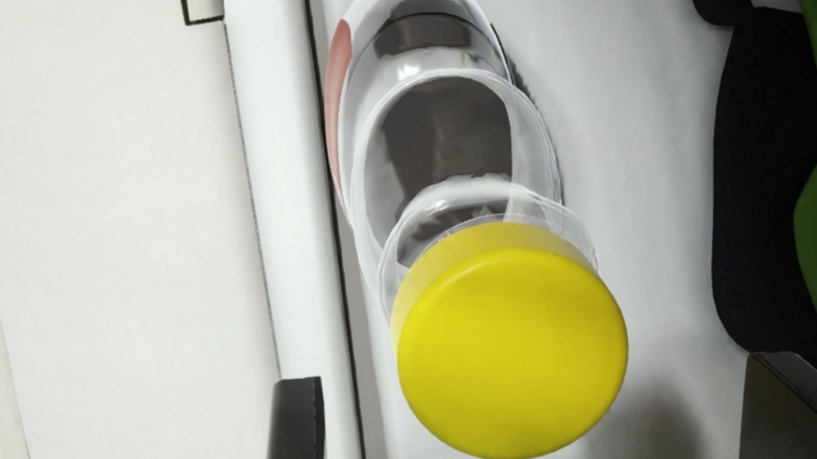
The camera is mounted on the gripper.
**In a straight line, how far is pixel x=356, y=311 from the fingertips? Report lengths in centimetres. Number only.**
28.2

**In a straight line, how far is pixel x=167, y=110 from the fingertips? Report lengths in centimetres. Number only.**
26.0

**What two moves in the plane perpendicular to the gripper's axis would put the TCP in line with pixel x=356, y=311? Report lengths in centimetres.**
left: 1.4 / down: 8.3

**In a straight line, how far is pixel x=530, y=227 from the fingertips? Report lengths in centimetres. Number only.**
3.5

